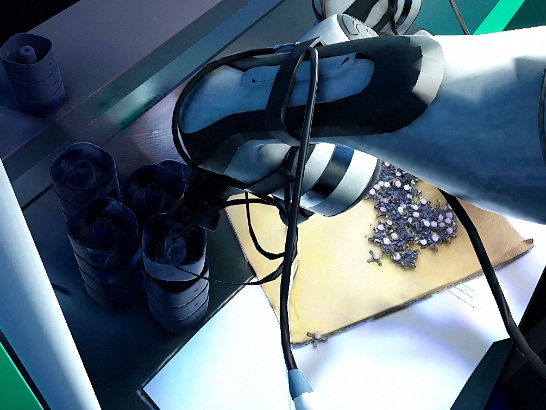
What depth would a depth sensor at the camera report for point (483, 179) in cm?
About 30.2cm.
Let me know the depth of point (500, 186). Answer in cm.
About 29.9cm.
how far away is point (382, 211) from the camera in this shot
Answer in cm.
About 101.9cm.
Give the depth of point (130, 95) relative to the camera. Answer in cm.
About 114.4cm.
